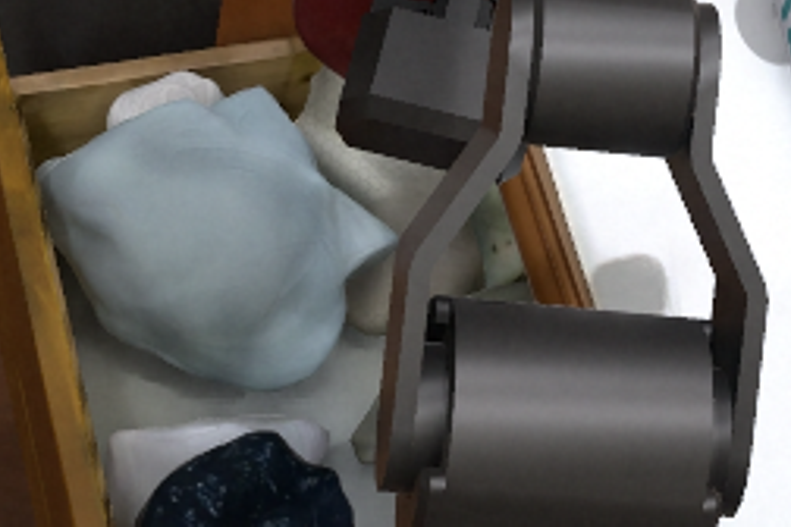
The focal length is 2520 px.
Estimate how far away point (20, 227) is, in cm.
110.7
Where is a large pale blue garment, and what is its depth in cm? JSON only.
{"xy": [227, 277], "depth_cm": 117.8}
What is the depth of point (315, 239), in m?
1.212
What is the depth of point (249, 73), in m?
1.262
